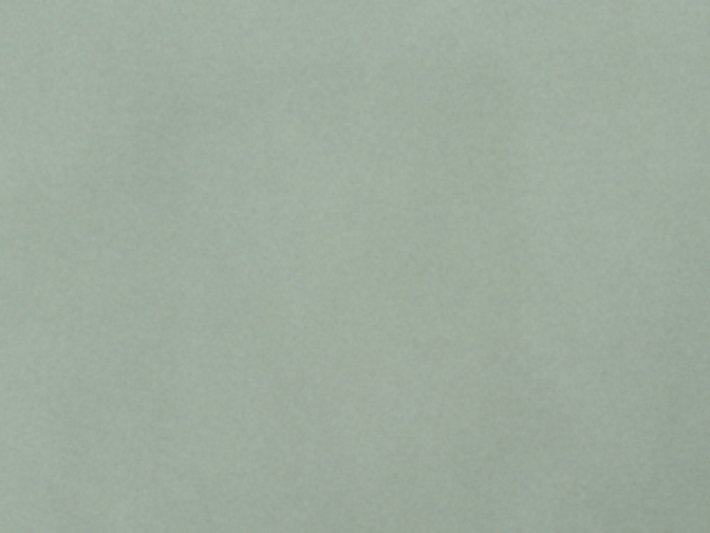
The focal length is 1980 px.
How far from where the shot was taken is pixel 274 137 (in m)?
0.11

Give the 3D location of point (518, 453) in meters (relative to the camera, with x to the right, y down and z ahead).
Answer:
(0.009, 0.010, 0.109)

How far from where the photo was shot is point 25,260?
0.11 metres

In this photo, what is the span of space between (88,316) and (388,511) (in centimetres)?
1.9

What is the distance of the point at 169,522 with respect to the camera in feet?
0.35

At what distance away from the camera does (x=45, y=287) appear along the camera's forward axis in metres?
0.11

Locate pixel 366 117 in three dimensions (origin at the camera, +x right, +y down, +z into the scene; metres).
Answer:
(0.001, -0.008, 0.109)

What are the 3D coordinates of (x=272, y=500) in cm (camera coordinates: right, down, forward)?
(-0.5, 1.3, 10.8)

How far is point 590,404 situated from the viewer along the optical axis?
10.9 cm

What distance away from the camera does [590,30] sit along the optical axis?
109mm

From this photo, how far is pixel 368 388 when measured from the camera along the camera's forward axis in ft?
0.36

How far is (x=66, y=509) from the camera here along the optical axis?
0.354ft

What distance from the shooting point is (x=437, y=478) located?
109mm

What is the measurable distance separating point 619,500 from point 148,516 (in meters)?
0.03
